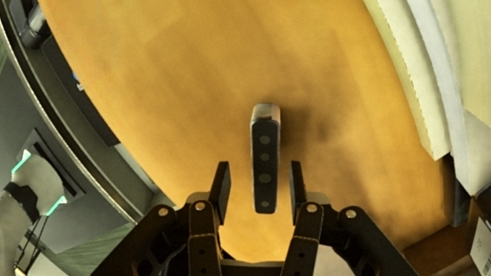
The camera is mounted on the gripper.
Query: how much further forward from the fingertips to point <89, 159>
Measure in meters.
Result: 0.129 m
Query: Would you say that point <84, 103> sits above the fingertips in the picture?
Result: yes
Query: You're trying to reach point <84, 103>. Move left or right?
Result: left
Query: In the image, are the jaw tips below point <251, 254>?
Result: no
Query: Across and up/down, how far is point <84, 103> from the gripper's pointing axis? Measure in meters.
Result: 0.285 m left / 0.012 m down
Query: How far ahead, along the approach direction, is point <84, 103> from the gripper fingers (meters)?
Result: 0.153 m
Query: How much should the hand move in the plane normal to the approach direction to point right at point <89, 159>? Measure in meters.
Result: 0.294 m left / 0.103 m down
